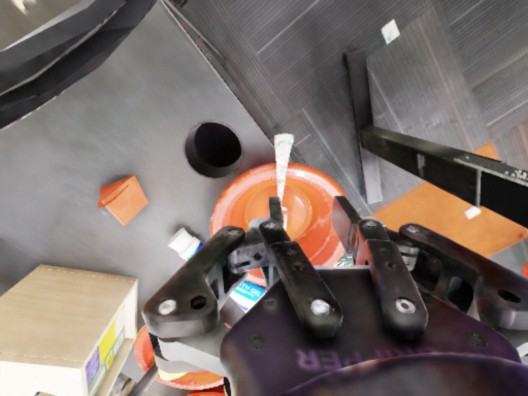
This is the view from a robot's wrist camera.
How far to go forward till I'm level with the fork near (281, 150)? 0.082 m.
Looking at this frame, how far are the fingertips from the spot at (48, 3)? 0.327 m.
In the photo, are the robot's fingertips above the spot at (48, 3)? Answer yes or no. No.
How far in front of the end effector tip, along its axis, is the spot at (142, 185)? 0.155 m.
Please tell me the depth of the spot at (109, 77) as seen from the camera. 0.277 m.
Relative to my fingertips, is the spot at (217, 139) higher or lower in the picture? Higher.
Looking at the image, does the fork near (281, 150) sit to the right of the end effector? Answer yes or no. No.
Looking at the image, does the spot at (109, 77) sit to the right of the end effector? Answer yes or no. No.
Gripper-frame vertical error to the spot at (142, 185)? Down: 0.042 m.
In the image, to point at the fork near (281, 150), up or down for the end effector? Up.
